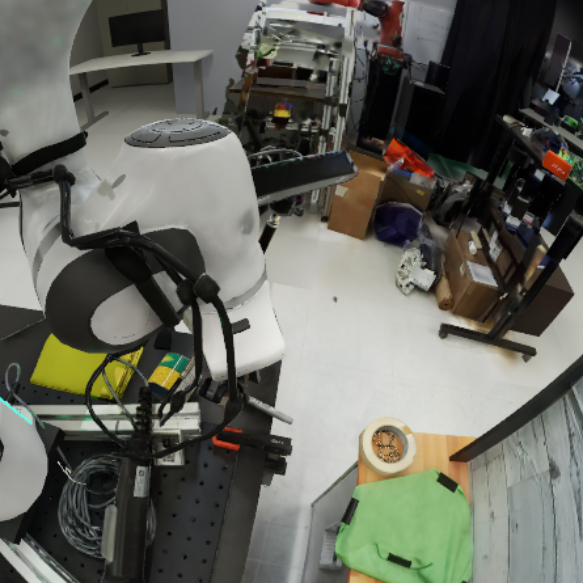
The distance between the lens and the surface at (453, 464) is 24 inches.
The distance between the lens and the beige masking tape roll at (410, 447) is 24 inches.
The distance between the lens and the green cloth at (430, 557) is 18 inches.
